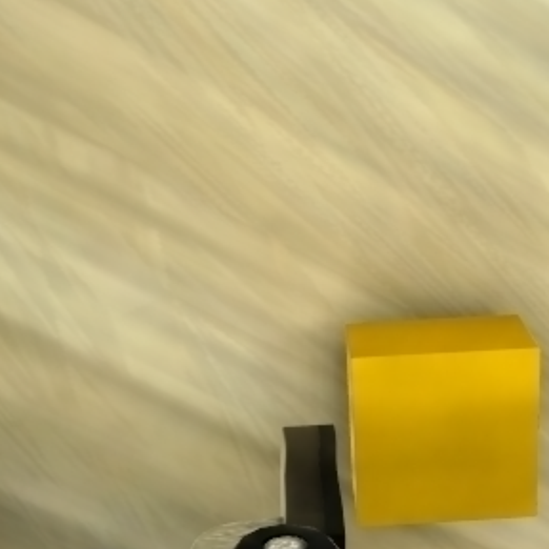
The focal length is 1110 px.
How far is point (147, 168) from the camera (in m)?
0.197
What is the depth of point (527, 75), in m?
0.194
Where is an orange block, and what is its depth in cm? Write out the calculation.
Position in the image: (460, 458)
Edges: (440, 318), (451, 522)
Apparent size = √((451 - 440)² + (522 - 318)²) = 204 px
Actual size ≈ 3.6 cm
Distance from the camera = focal length × actual size / apparent size = 1110 × 3.6 / 204 = 19.6 cm
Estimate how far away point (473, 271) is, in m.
0.206
